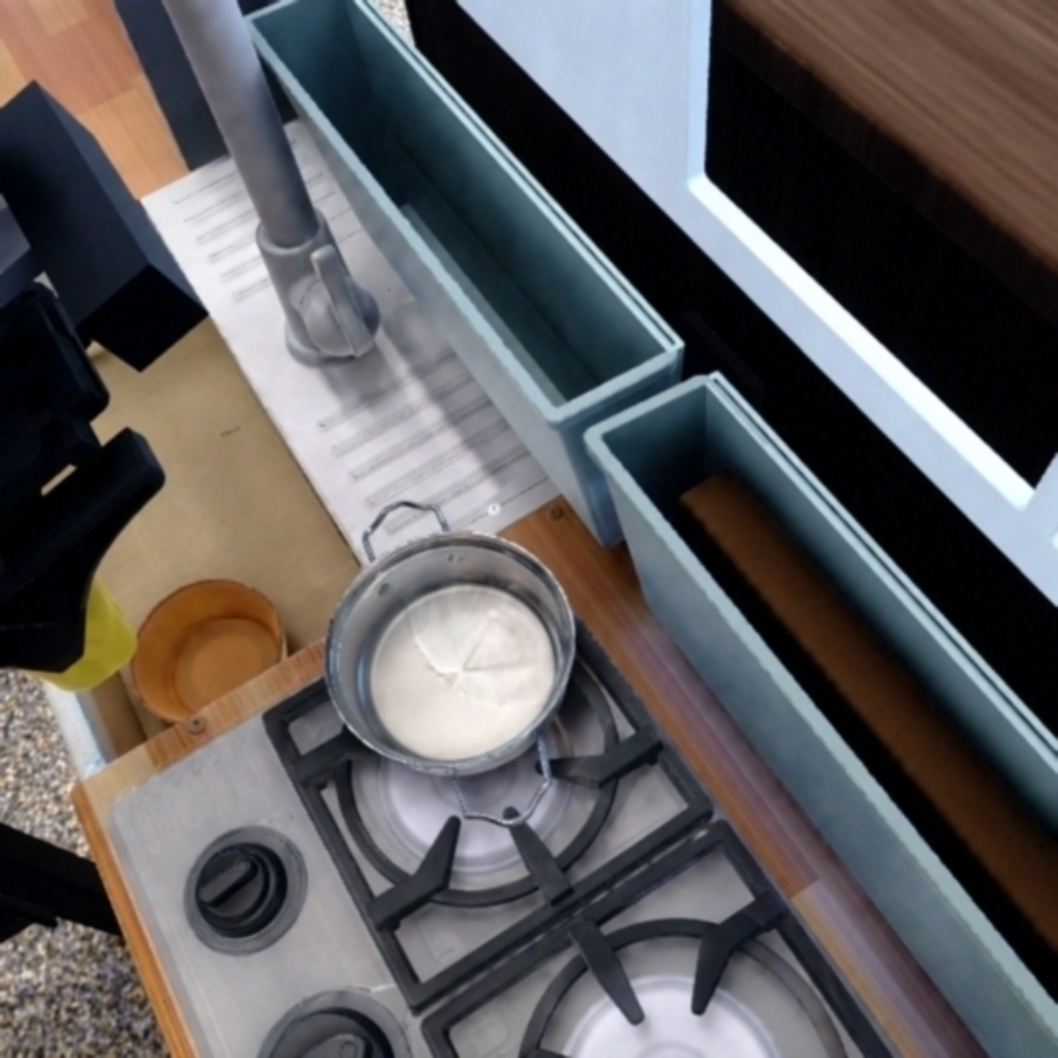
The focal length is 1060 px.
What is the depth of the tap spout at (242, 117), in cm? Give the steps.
True size ≈ 2.5 cm
Edges: (220, 128), (274, 104)
Size in the image = sqrt((274 - 220)^2 + (128 - 104)^2) = 59 px
Distance from the camera = focal length * true size / size in the image = 1060 * 2.5 / 59 = 44.9 cm
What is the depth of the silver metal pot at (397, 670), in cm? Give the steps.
True size ≈ 9.8 cm
Edges: (416, 768), (502, 538)
Size in the image = sqrt((502 - 416)^2 + (768 - 538)^2) = 246 px
Distance from the camera = focal length * true size / size in the image = 1060 * 9.8 / 246 = 42.2 cm
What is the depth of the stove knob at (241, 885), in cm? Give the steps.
True size ≈ 3.5 cm
Edges: (241, 843), (241, 938)
Size in the image = 938 - 843 = 95 px
Distance from the camera = focal length * true size / size in the image = 1060 * 3.5 / 95 = 39.1 cm
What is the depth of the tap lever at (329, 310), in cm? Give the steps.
True size ≈ 3.2 cm
Edges: (307, 328), (360, 286)
Size in the image = sqrt((360 - 307)^2 + (328 - 286)^2) = 68 px
Distance from the camera = focal length * true size / size in the image = 1060 * 3.2 / 68 = 49.9 cm
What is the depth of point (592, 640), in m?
0.446
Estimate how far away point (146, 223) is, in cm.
29.8
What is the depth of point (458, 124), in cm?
40.0
